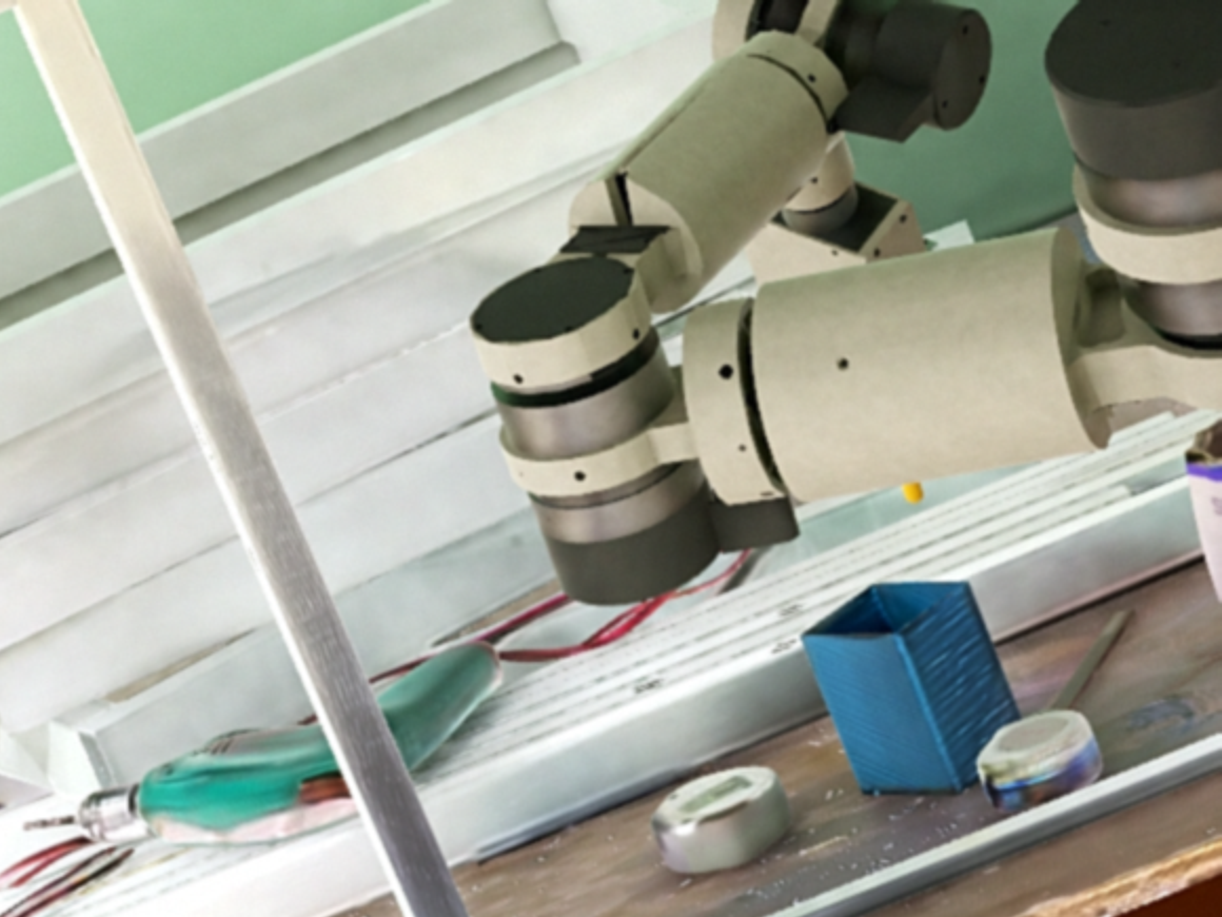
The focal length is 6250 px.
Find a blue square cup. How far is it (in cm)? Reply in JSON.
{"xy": [898, 707], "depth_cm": 310.9}
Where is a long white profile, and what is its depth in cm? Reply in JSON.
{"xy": [706, 606], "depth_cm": 341.1}
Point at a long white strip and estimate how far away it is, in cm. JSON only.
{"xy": [1027, 837], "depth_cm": 299.9}
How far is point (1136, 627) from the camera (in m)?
3.240
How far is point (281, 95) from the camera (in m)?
3.808
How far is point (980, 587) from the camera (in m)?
3.287
